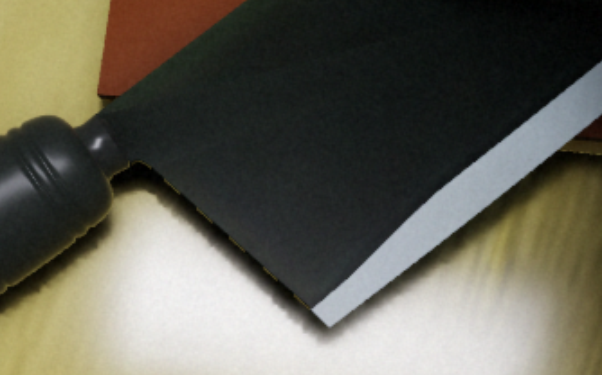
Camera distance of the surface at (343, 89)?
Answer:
33.8 centimeters
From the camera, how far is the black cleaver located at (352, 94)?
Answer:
33.7 centimeters
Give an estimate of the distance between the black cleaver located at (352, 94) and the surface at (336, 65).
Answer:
1.0 centimeters
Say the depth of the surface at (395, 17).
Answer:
34.5 centimeters
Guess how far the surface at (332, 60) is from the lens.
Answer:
34.1 centimeters
